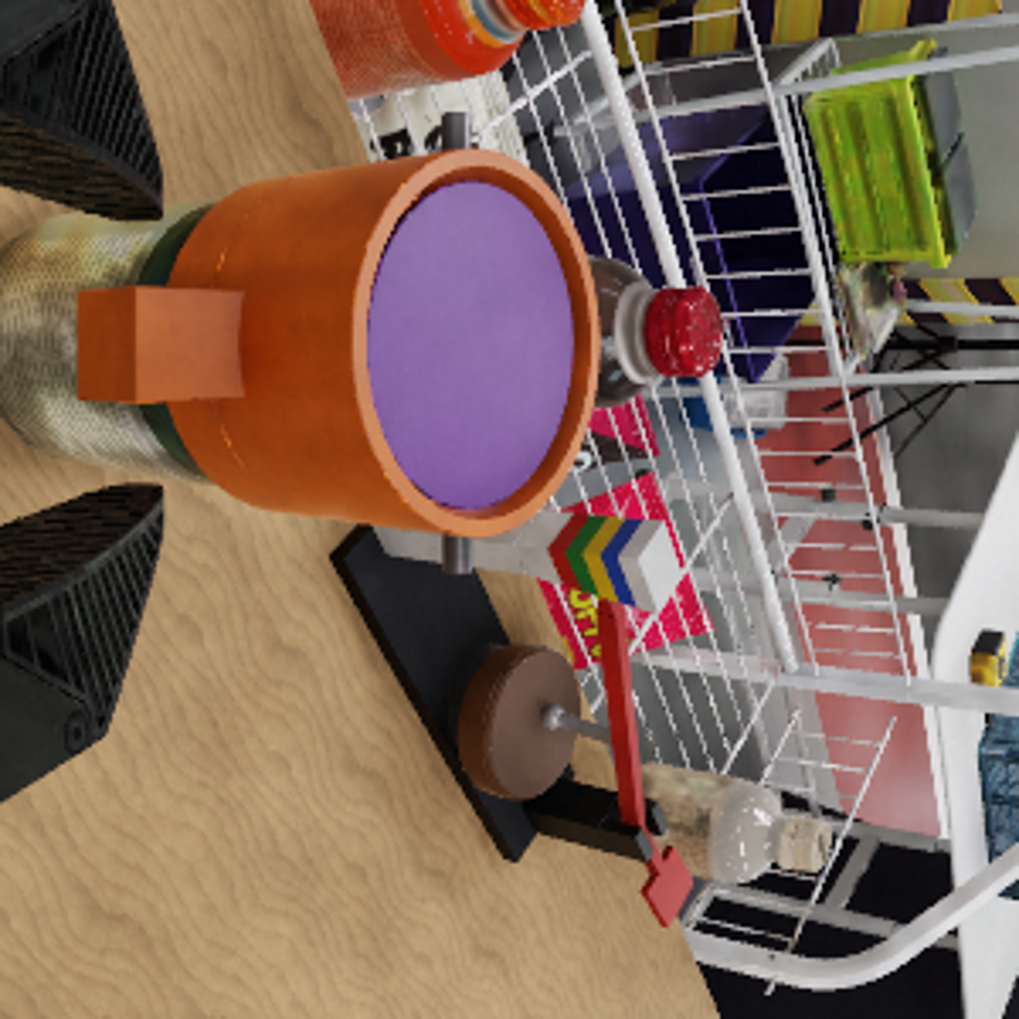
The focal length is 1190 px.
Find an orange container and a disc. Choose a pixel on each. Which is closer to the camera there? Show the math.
Orange container: pixel (293, 334), depth: about 20.3 cm
Disc: pixel (511, 341), depth: about 23.3 cm
Comparison: 20.3 < 23.3
Closer: orange container
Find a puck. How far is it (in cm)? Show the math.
Location: (490, 718)
Edge pixels: (499, 797), (537, 645)
Size in the image = sqrt((537 - 499)^2 + (797 - 645)^2) = 157 px
Physical size: about 6.0 cm
Distance = focal length * physical size / size in the image = 1190 * 6.0 / 157 = 45.5 cm
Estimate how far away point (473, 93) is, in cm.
72.2
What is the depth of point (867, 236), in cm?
191.0
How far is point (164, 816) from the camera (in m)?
0.34
